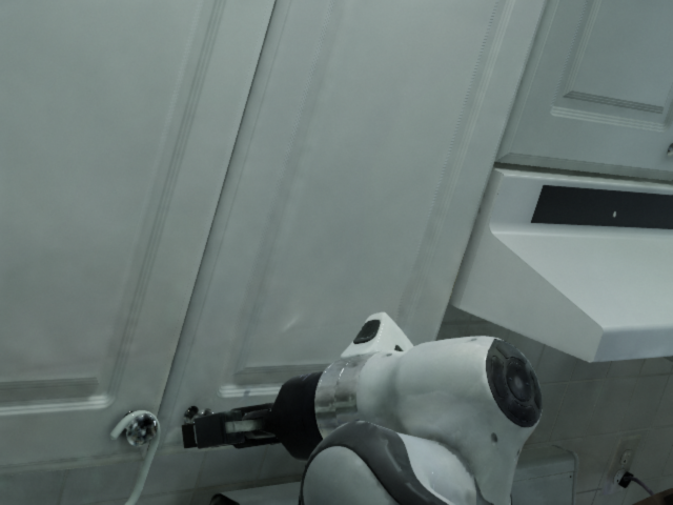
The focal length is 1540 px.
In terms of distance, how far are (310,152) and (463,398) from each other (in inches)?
13.13

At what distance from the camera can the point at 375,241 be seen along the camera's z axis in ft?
4.976

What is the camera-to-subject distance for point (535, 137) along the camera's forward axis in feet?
5.407

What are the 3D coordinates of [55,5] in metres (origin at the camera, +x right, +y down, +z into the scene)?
(-0.208, -0.182, 1.139)

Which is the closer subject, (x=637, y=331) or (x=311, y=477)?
(x=311, y=477)

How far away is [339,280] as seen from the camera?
1499 millimetres

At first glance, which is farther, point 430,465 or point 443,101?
point 443,101

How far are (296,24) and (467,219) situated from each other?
37.0 centimetres

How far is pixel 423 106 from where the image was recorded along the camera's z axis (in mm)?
1491

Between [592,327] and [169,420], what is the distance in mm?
461

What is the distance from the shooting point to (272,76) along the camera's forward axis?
1.330 meters

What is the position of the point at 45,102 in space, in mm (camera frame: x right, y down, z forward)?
(-220, -113, 1165)

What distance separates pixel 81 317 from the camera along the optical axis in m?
1.272

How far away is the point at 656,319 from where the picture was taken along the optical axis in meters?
1.679

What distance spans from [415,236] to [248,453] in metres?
0.555

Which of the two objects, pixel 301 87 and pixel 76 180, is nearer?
pixel 76 180

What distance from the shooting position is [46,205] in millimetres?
1203

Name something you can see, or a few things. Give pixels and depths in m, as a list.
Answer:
- white hanger (148,456): 1.376 m
